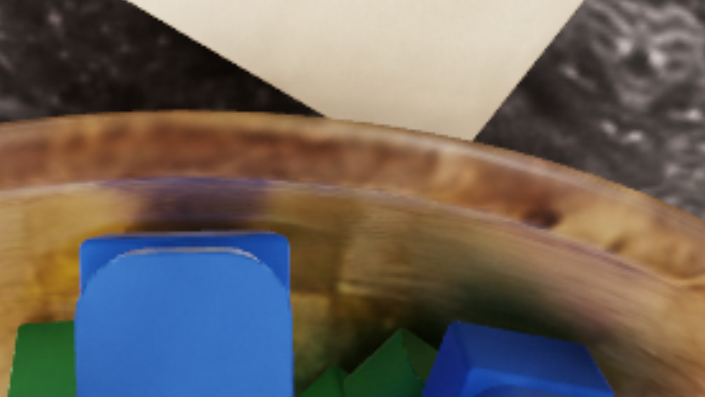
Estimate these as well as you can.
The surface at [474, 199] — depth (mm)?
159
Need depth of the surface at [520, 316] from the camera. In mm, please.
248
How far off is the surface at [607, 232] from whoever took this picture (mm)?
165
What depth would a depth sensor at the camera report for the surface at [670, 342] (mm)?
217
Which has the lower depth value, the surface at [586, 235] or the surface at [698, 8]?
surface at [586, 235]
